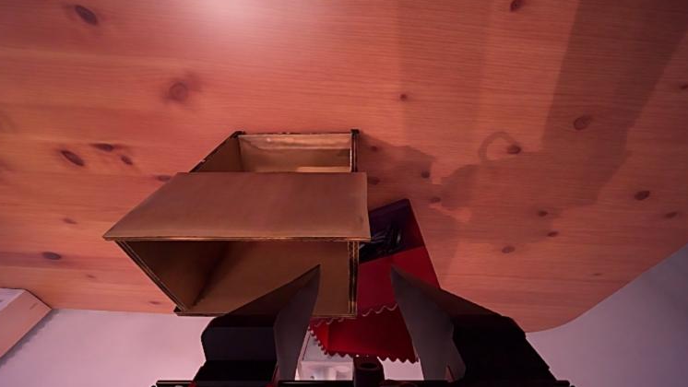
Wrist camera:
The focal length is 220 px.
[request] Could you tell me how far apart the point at (512, 119) and the brown cardboard box near (207, 254) really are?
a: 367 millimeters
b: 114 millimeters
c: 63 millimeters
d: 204 millimeters
[reply] a
[request] Say the depth of the brown cardboard box near (207, 254).
a: 215 millimeters
b: 365 millimeters
c: 621 millimeters
d: 1057 millimeters
[reply] a
[request] Please estimate how far the point at (14, 316) lies from the point at (553, 146).
a: 229 millimeters
b: 2241 millimeters
c: 1048 millimeters
d: 490 millimeters
[reply] c
[request] Distance to the point at (75, 340) exceeds distance to the point at (553, 146) by how much?
a: 621 millimeters
b: 383 millimeters
c: 236 millimeters
[reply] c
[request] Does the gap between the lens and the point at (306, 228) exceed 60 millimeters?
a: Yes
b: No
[reply] a
[request] Check whether the distance from the camera to the point at (14, 316) exceeds 1000 millimeters.
a: No
b: Yes
[reply] a
[request] What's the length of the vector from the point at (41, 150) to the point at (555, 215)?
a: 356 millimeters
b: 746 millimeters
c: 515 millimeters
[reply] b
[request] Estimate how far from the lens the point at (512, 119) is.
a: 264 millimeters
b: 439 millimeters
[reply] a
